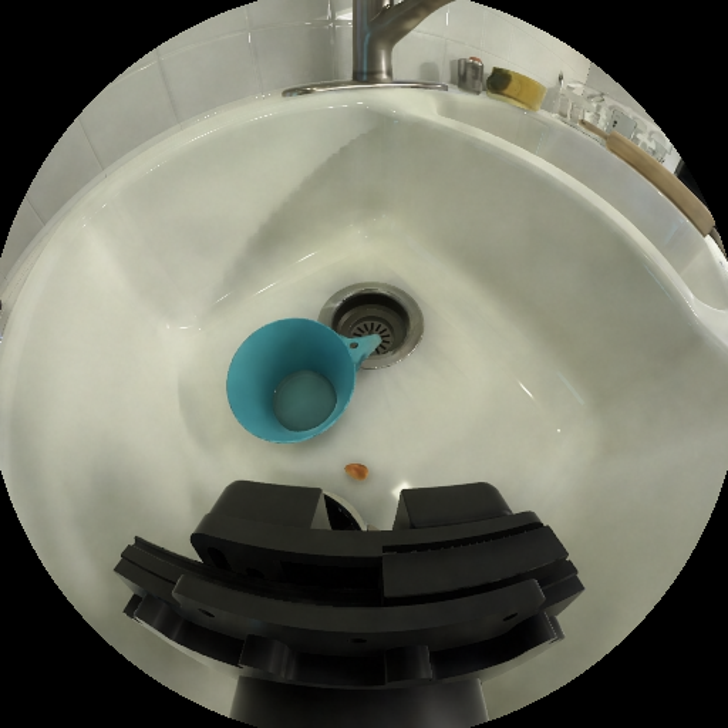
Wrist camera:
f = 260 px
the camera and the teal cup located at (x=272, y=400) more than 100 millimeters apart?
Yes
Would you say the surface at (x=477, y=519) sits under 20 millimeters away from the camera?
No
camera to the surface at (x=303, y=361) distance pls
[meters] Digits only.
0.229
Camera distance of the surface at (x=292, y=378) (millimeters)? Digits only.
238
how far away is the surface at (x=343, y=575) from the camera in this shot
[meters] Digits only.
0.033
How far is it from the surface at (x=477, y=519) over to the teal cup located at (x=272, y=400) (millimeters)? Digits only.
217
